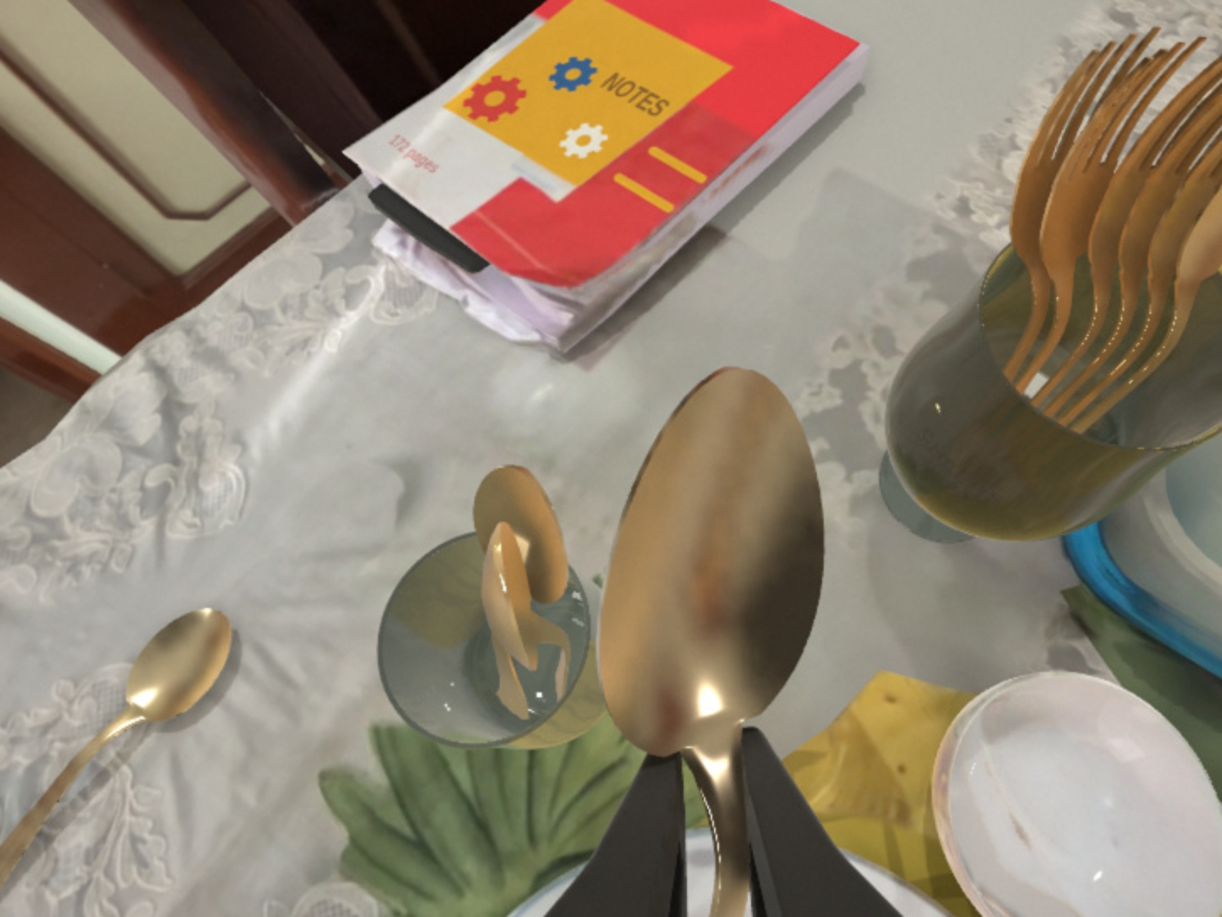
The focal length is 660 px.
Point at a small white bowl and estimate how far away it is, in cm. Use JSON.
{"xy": [1067, 755], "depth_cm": 27.3}
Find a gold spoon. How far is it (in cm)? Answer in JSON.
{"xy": [711, 561], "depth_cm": 9.1}
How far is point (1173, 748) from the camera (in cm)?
24.6
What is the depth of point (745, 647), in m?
0.097
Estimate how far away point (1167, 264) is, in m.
0.192
